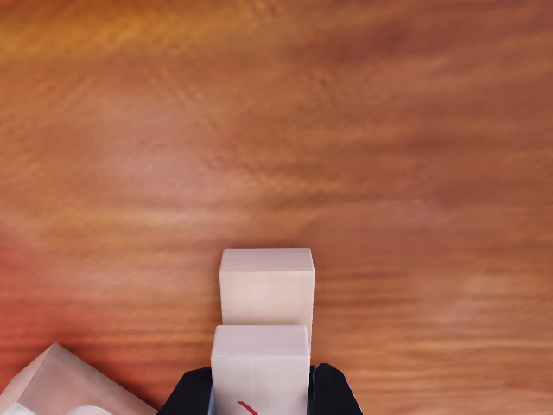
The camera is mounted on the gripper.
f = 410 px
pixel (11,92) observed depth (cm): 11.8
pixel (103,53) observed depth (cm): 11.4
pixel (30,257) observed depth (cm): 14.2
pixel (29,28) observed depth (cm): 11.1
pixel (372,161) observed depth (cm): 13.0
